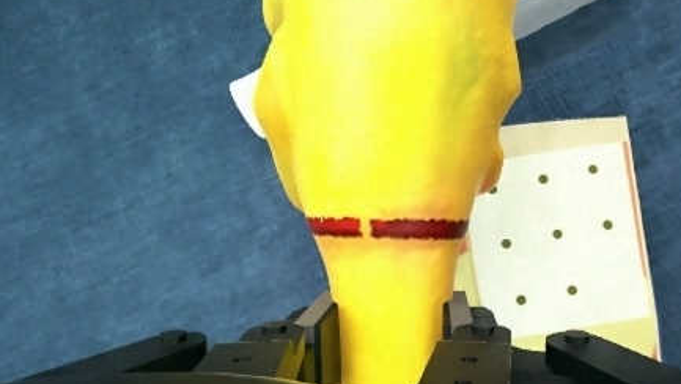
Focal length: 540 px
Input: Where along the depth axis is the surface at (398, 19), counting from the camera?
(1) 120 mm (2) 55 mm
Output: (1)
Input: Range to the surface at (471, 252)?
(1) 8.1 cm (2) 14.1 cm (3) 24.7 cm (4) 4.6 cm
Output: (3)
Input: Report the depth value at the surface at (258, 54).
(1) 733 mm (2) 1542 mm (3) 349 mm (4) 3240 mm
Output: (3)
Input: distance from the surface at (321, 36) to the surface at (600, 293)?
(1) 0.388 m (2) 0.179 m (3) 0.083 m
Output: (2)
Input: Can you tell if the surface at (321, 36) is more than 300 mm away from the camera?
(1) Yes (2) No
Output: (2)
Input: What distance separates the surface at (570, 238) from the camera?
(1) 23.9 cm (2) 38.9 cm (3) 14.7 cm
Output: (1)
